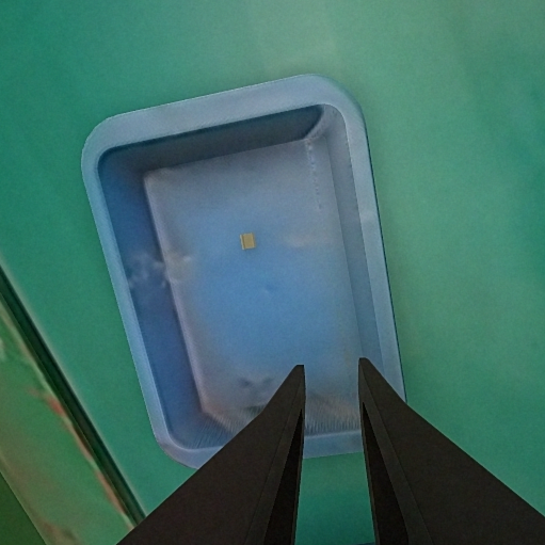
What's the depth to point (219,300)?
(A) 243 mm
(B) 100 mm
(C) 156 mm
(C) 156 mm
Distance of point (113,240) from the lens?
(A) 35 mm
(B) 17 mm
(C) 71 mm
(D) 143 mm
(D) 143 mm
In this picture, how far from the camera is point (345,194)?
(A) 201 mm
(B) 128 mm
(B) 128 mm
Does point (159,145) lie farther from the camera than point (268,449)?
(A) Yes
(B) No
(A) Yes
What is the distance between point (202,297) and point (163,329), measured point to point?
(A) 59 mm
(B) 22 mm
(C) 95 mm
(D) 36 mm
(B) 22 mm
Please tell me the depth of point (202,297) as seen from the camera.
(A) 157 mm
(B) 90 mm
(A) 157 mm
